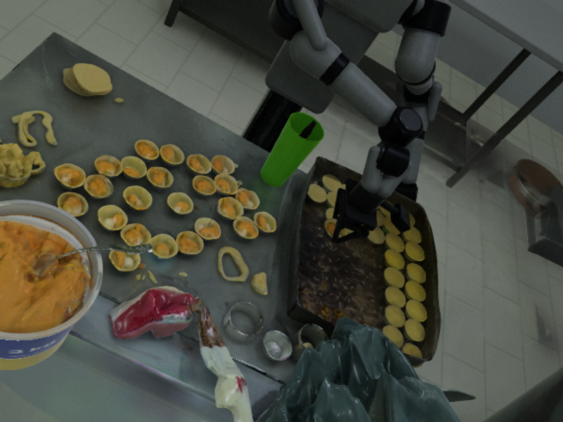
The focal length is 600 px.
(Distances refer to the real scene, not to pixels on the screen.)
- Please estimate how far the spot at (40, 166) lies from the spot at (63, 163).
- About 4.7 cm.
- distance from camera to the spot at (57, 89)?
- About 121.6 cm.
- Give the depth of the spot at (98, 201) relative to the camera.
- About 109.7 cm.
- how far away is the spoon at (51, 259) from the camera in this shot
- About 79.0 cm.
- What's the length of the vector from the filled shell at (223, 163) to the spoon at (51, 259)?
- About 55.6 cm.
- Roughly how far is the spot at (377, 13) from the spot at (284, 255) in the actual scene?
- About 54.2 cm.
